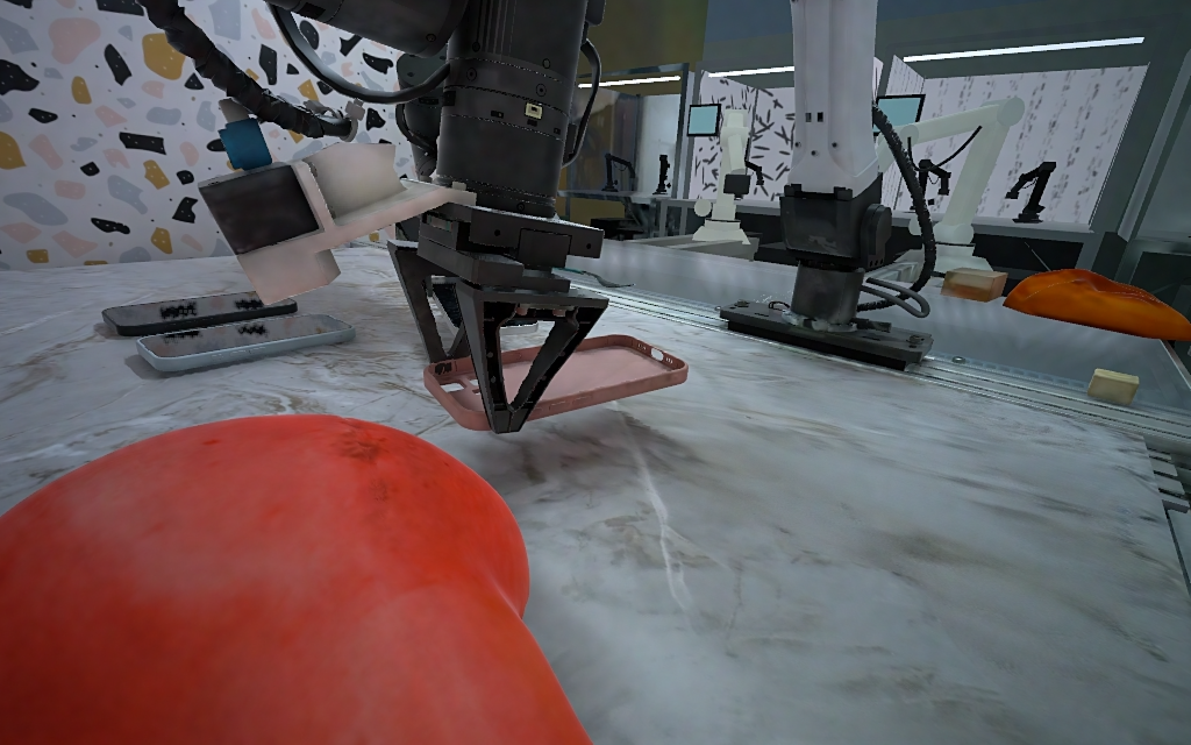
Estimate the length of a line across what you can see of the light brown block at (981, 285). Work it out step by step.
Physical size ~ 9.3 cm
Endpoints: (943, 280), (1003, 288)
Size in pixels = sqrt((1003 - 943)**2 + (288 - 280)**2) = 61 px
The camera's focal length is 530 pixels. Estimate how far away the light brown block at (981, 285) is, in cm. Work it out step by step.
Distance from the camera = focal length * physical size / size in pixels = 530 * 9.3 / 61 = 80.8 cm
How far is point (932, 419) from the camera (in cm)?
38.0
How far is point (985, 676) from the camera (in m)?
0.179
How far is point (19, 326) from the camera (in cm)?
47.6
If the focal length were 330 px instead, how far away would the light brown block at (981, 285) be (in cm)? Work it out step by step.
Distance from the camera = focal length * physical size / size in pixels = 330 * 9.3 / 61 = 50.3 cm
